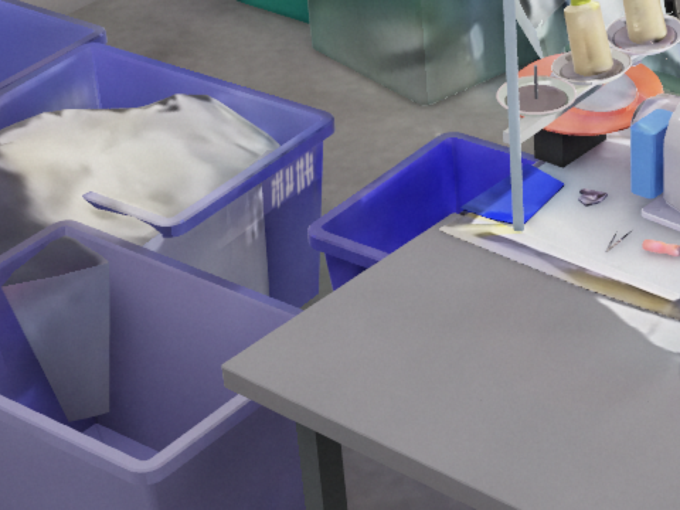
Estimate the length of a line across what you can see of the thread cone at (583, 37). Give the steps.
Actual size ≈ 6.0 cm
Endpoints: (569, 40), (606, 33)
Size in the image = sqrt((606 - 569)^2 + (40 - 33)^2) = 38 px
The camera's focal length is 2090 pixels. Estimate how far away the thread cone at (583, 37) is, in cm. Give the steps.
Distance = focal length * actual size / size in the image = 2090 * 6.0 / 38 = 330.0 cm
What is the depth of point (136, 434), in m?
4.193
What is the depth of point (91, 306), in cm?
406.8
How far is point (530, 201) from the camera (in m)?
3.446
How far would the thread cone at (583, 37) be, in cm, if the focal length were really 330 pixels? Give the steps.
Distance = focal length * actual size / size in the image = 330 * 6.0 / 38 = 52.1 cm
